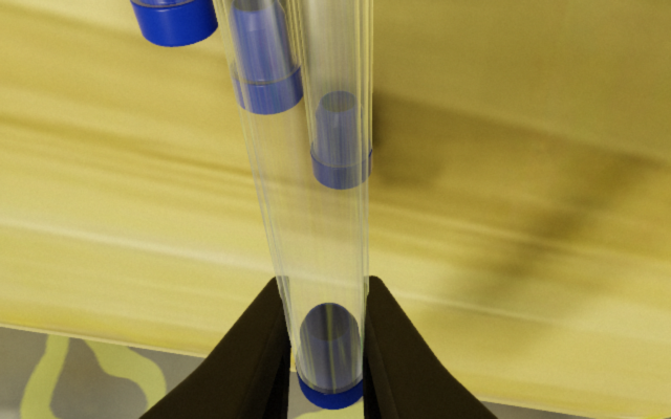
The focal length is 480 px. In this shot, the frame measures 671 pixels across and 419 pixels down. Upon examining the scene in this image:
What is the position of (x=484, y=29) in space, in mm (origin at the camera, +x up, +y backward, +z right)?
(40, -105, 33)

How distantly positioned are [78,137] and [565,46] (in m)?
0.13

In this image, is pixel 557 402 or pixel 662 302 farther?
pixel 557 402

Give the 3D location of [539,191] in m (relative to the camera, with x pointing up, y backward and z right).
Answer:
(0.005, -0.142, 0.061)

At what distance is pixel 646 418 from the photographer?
0.28 metres

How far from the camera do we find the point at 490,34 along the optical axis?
0.346ft

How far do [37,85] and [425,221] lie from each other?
0.12 metres

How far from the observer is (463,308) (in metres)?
0.20

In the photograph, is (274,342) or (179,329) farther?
(179,329)

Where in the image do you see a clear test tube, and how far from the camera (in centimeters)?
[305, 184], 5.6 centimeters

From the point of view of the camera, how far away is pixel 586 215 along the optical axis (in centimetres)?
14.9

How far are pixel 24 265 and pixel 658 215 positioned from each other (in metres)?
0.23

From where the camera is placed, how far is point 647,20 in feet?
0.33

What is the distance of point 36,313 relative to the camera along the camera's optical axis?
22.1 cm

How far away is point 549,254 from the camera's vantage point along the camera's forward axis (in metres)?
0.17

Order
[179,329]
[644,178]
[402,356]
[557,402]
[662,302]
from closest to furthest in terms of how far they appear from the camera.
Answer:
1. [402,356]
2. [644,178]
3. [662,302]
4. [179,329]
5. [557,402]

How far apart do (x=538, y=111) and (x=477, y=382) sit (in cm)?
18.1

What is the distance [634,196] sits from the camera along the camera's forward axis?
0.465 ft
